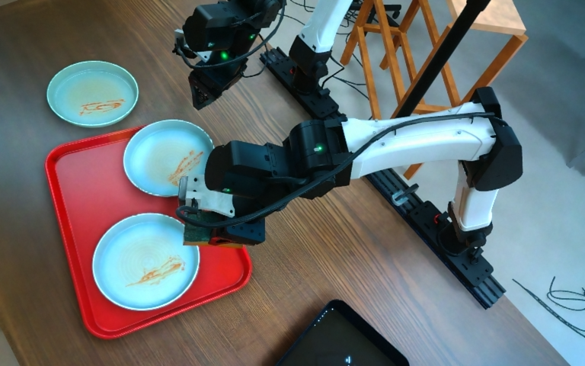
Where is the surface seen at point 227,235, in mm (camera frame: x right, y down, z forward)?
(-90, 72, 611)

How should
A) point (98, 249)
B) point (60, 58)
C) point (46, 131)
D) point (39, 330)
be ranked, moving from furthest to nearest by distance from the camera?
point (60, 58), point (46, 131), point (98, 249), point (39, 330)

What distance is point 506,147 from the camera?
516 mm

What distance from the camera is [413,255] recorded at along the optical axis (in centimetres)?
94.0

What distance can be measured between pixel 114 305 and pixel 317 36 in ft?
2.13

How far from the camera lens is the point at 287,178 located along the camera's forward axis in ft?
1.68

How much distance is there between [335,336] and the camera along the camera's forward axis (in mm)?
810

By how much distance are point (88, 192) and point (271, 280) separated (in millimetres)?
396

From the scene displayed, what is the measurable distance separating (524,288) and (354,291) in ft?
4.17

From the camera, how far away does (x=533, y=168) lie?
7.173ft

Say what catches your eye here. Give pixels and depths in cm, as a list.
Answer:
- plate (132, 280): 78.9 cm

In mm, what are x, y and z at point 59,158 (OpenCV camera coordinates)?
(-468, -50, 885)

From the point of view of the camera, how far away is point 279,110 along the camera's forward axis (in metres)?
1.07

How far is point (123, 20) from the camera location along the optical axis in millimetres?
1116

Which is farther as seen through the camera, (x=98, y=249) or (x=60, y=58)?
(x=60, y=58)

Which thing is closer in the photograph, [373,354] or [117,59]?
[373,354]

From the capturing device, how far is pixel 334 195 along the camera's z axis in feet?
3.21

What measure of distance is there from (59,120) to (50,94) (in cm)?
6.5
